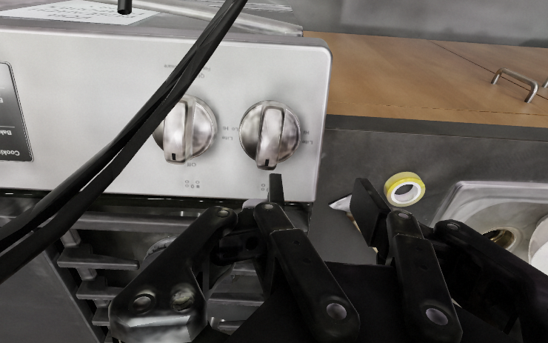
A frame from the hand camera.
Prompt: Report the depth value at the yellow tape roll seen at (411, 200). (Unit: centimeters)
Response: 35.8 cm.

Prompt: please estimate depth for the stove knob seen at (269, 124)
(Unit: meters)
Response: 0.207 m.

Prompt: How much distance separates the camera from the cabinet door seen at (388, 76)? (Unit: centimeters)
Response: 58.3 cm.

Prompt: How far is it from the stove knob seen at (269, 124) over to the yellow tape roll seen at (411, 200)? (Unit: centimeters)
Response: 24.1 cm.

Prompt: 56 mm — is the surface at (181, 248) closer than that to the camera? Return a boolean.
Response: False

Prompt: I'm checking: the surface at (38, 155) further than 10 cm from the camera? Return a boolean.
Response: True

